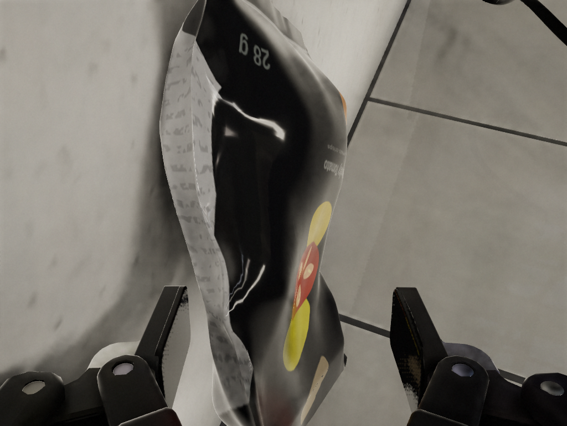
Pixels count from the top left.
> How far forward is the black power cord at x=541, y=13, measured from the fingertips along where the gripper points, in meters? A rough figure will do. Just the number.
0.24
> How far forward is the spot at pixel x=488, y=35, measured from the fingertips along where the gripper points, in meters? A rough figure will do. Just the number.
0.37
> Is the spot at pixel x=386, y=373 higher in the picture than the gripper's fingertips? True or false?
false
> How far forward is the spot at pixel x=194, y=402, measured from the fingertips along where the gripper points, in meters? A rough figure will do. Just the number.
0.05
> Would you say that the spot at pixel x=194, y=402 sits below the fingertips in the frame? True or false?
true
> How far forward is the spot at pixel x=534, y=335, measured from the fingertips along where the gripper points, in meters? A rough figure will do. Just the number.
0.12
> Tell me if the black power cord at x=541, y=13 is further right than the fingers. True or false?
true
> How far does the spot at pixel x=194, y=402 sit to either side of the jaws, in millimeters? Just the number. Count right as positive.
-46
